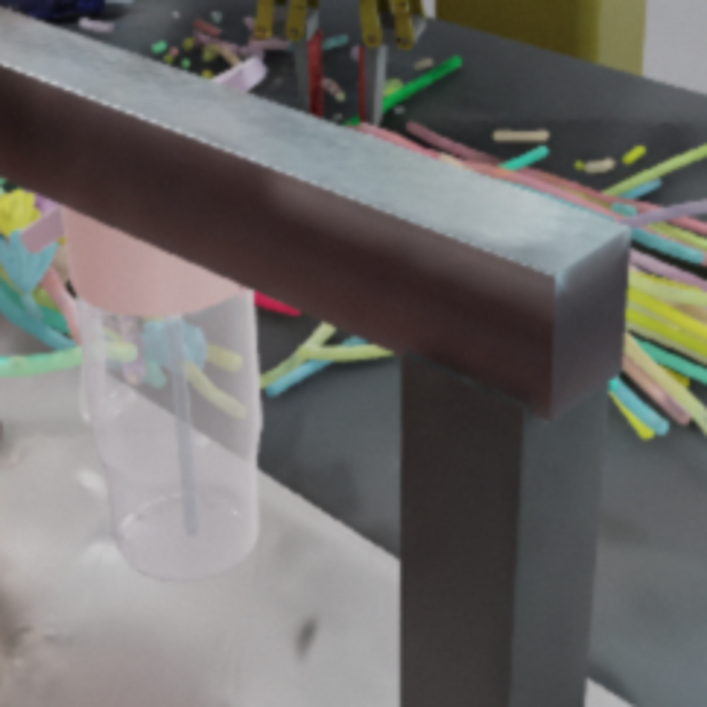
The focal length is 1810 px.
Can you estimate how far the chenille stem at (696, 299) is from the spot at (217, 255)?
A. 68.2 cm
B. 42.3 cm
B

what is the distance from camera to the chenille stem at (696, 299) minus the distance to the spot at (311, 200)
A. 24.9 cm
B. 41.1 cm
B

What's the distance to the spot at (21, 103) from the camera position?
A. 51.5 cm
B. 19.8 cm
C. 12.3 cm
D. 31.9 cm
A

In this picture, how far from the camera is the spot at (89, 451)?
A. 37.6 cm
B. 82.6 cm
B

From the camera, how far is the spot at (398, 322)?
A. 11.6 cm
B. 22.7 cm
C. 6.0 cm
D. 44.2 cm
D

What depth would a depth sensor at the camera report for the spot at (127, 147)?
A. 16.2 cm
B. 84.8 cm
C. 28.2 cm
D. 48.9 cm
D

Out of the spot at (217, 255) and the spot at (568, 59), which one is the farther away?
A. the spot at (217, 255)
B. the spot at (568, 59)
B

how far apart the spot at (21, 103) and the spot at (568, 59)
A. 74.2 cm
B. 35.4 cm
A

